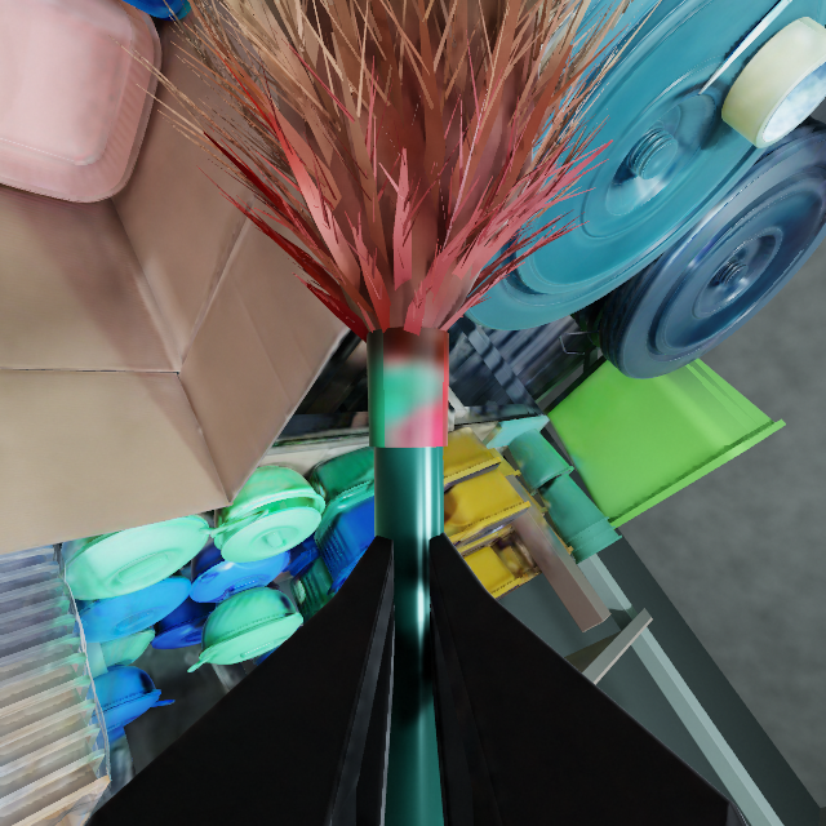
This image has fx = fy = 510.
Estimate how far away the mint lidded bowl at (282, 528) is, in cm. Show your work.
Physical size ~ 17.7 cm
Opposite edges: (223, 558), (318, 511)
Size in pixels = sqrt((318 - 223)**2 + (558 - 511)**2) = 106 px
Distance from the camera = focal length * physical size / size in pixels = 510 * 17.7 / 106 = 85.2 cm
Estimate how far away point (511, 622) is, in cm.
6.9
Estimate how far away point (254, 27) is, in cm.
9.1
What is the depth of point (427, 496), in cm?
10.3
